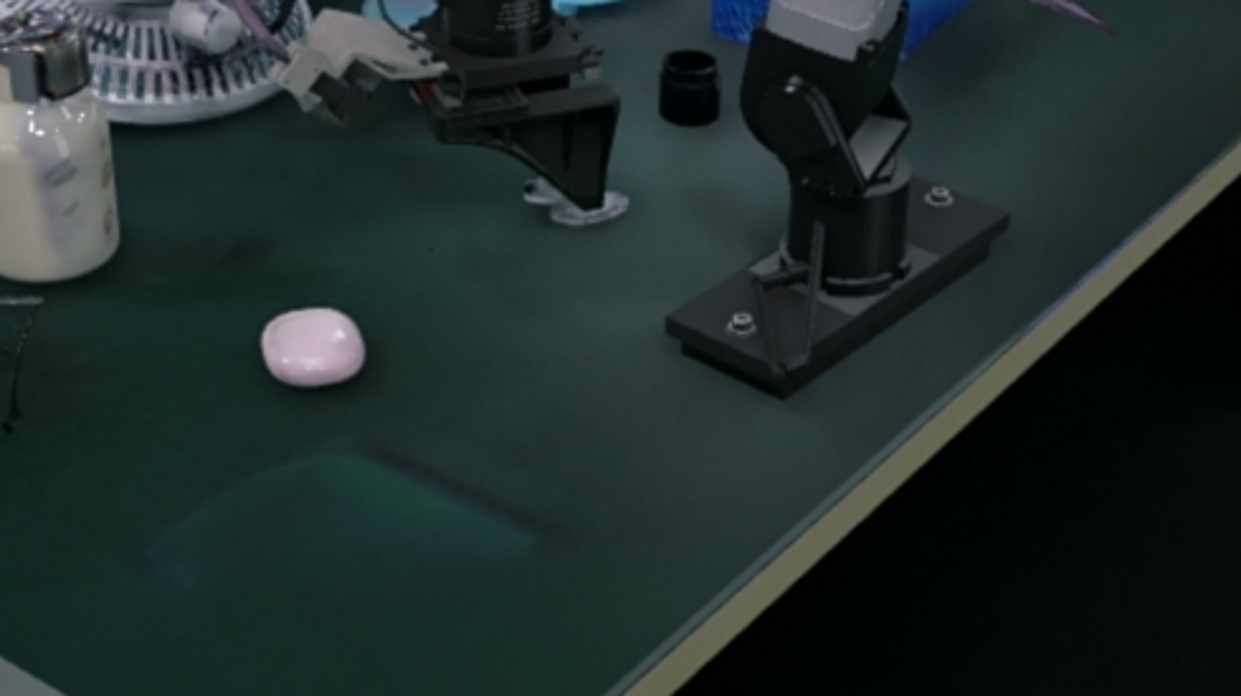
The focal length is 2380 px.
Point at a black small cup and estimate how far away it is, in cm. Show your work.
Position in the image: (682, 72)
Opposite edges: (658, 87), (721, 87)
Span in the image = 721 - 658 = 63 px
Actual span ≈ 3.8 cm
Distance from the camera = focal length × actual span / span in the image = 2380 × 3.8 / 63 = 143.6 cm
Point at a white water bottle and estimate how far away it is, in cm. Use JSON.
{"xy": [34, 191], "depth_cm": 122.4}
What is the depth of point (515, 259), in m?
1.299
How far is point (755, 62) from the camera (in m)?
1.183
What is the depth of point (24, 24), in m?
1.222
